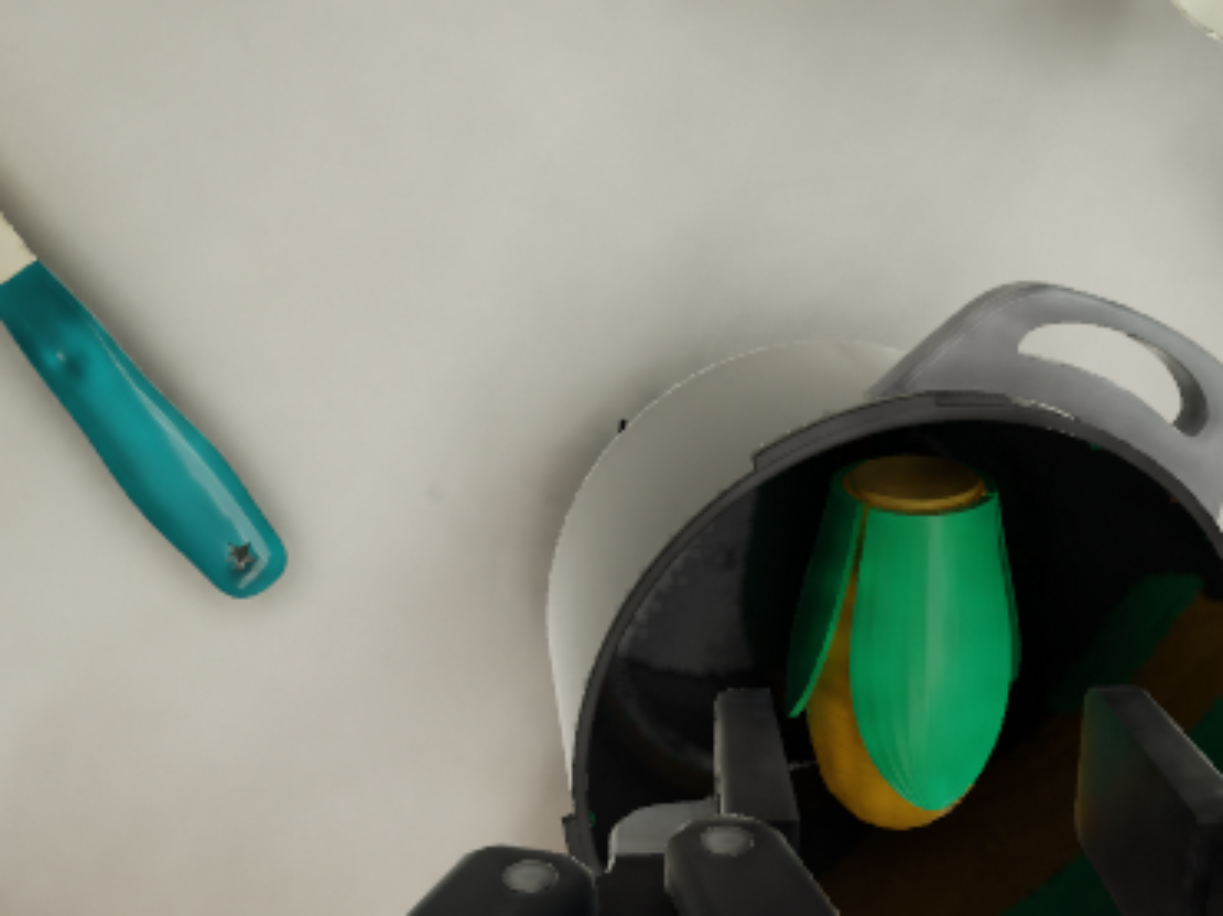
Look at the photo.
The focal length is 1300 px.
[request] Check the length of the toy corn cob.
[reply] About 74 mm
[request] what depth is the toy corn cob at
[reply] About 236 mm
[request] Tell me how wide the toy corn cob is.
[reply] About 43 mm
